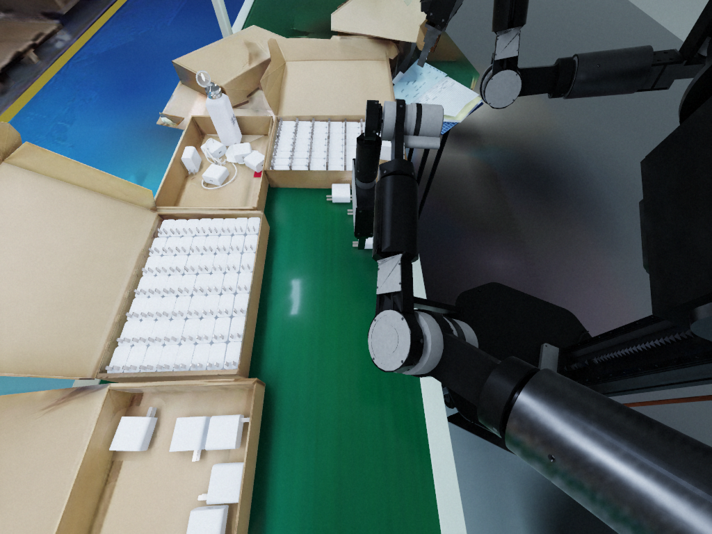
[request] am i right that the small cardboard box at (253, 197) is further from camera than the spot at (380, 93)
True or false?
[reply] False
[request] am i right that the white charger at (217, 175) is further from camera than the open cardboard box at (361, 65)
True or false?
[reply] False
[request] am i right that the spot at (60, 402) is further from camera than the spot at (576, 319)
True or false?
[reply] False
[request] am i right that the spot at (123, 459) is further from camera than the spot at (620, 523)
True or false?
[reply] True
